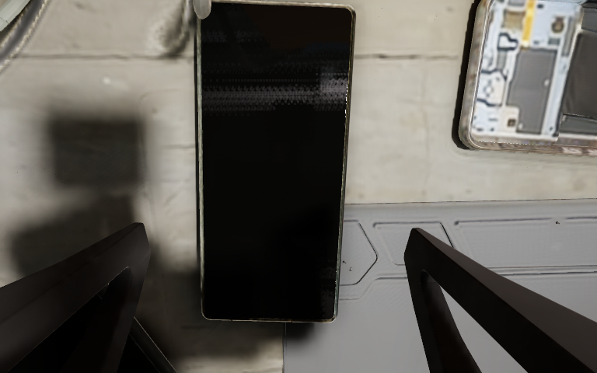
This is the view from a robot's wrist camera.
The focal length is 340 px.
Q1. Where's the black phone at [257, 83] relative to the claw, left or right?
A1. left

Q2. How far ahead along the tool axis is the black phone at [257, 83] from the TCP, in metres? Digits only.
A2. 0.081

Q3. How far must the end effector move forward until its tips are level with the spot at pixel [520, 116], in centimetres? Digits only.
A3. 8.1

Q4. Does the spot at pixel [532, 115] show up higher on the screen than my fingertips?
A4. yes

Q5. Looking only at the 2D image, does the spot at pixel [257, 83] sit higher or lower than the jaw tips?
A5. higher

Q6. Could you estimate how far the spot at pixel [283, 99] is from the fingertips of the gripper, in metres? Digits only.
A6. 0.081

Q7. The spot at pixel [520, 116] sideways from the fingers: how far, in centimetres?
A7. 12.7 right

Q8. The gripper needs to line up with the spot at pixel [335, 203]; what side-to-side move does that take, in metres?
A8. 0.028 right

